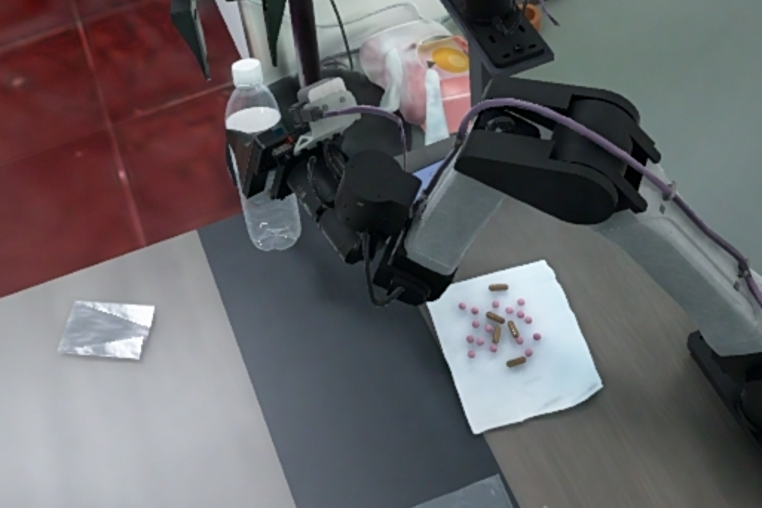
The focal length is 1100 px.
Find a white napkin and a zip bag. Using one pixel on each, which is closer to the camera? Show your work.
White napkin: at (574, 369), depth ≈ 111.5 cm
Zip bag: at (116, 331), depth ≈ 123.9 cm
Comparison: 111.5 < 123.9
Answer: white napkin
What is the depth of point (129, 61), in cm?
267.4
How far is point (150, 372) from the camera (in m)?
1.208
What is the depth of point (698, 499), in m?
1.012
